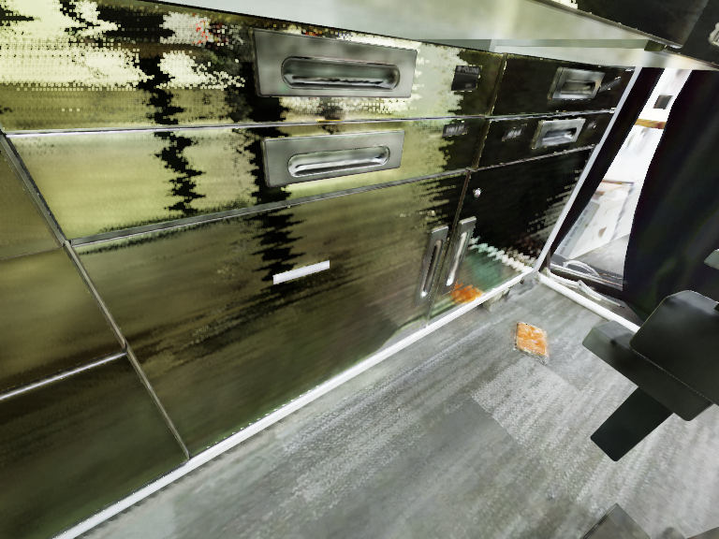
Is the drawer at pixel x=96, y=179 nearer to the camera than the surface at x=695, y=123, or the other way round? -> drawer at pixel x=96, y=179
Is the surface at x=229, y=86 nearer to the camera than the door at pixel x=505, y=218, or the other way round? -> surface at x=229, y=86
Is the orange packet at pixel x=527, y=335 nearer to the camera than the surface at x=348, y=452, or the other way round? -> surface at x=348, y=452
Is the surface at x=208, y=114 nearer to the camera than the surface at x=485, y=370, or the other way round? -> surface at x=208, y=114
